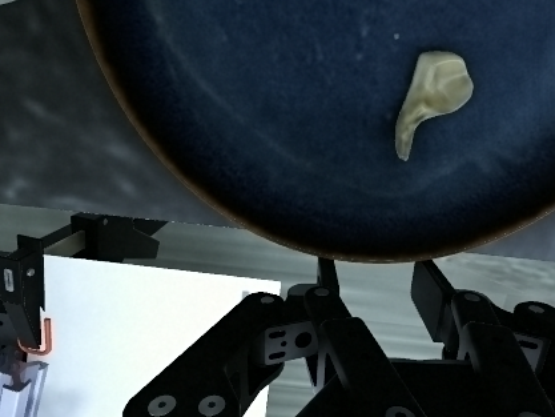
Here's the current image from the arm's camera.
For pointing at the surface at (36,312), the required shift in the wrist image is down.
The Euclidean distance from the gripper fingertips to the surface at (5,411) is 33.0cm.
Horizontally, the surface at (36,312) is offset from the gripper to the left.
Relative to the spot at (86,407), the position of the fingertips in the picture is higher.
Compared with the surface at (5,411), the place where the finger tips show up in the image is higher.
